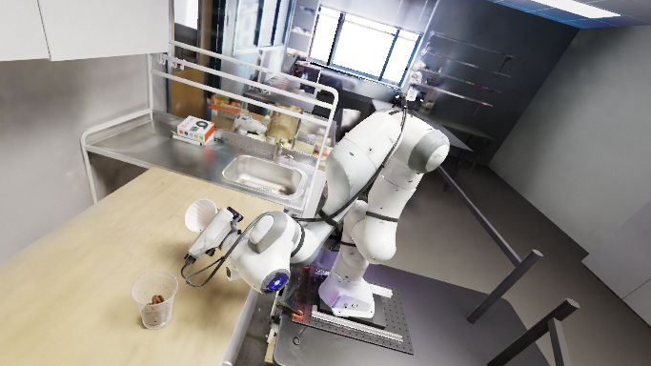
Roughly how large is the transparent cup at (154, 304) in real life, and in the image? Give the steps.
Physical size ≈ 14.0 cm
Opposite edges: (154, 271), (154, 328)
Size in pixels = 328 - 271 = 57 px
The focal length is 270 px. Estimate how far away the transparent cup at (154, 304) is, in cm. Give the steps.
Distance = focal length * physical size / size in pixels = 270 * 14.0 / 57 = 66.3 cm
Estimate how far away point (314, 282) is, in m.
1.136
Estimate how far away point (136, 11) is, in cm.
100.7
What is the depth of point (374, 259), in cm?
79.3
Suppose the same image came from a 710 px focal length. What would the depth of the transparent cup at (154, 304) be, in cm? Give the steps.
Distance = focal length * physical size / size in pixels = 710 * 14.0 / 57 = 174.4 cm
